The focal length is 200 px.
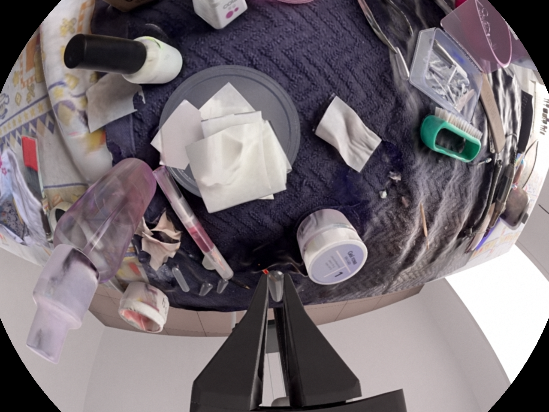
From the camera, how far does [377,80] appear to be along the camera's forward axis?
124 millimetres

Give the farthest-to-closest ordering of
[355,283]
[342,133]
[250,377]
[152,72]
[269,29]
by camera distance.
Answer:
[355,283]
[342,133]
[269,29]
[152,72]
[250,377]

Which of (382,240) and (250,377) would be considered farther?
(382,240)

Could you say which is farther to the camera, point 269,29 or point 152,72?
point 269,29

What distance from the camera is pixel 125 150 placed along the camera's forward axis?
0.126 m

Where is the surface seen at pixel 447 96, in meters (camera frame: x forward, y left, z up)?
(0.118, -0.155, 0.098)

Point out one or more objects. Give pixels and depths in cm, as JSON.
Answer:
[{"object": "green nail brush", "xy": [463, 131], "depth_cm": 12.5}, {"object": "white polish bottle", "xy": [165, 64], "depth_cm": 8.1}, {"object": "purple spray bottle", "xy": [120, 199], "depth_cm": 9.1}]

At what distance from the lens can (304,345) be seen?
6.3 cm

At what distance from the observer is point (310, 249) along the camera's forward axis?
0.151 meters

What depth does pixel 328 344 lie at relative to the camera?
2.45 inches

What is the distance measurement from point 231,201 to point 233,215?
0.101 ft

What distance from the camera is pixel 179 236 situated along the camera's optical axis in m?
0.170

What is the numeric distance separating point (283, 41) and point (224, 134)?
0.249 ft

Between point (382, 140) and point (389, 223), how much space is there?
0.317ft

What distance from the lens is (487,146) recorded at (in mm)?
160

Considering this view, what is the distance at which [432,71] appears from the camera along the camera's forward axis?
0.106 metres

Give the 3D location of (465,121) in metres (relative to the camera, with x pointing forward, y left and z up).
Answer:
(0.119, -0.177, 0.078)

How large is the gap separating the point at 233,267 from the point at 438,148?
0.234 meters
